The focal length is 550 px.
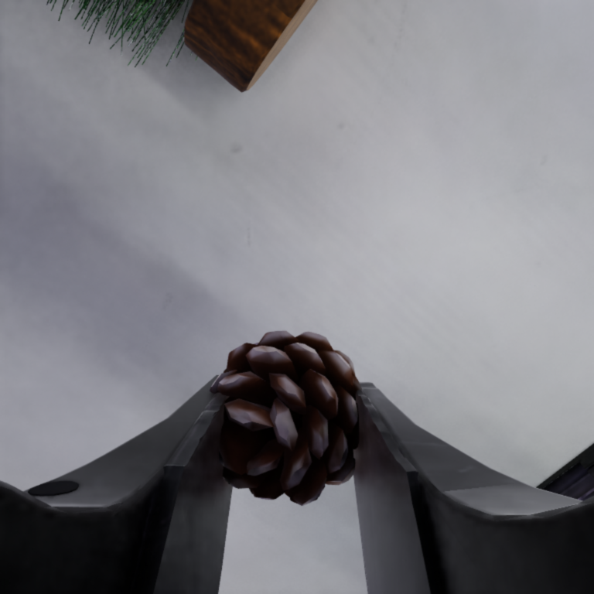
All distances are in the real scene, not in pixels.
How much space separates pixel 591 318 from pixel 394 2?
15.5 cm

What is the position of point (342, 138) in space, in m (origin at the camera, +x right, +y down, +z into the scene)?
(0.017, -0.060, 0.207)

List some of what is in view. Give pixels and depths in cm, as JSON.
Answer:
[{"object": "brown pine cone ornament", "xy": [286, 425], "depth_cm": 11.2}]

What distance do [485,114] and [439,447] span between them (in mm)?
153

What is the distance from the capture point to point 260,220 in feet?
0.718

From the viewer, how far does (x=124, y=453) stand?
89mm

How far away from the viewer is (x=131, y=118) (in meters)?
0.202

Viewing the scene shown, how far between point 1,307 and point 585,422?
0.888 ft

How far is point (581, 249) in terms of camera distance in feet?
0.746

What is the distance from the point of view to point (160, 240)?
221 mm

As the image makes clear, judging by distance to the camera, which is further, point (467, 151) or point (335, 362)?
point (467, 151)

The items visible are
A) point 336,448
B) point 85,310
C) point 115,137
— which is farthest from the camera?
point 85,310

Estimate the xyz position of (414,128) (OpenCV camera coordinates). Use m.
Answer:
(0.044, -0.064, 0.207)

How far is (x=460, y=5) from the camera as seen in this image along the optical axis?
7.51 inches

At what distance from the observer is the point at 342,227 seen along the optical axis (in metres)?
0.221

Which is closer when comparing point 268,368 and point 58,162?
point 268,368

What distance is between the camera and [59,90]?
0.198 meters

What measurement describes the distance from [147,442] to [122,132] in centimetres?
14.6
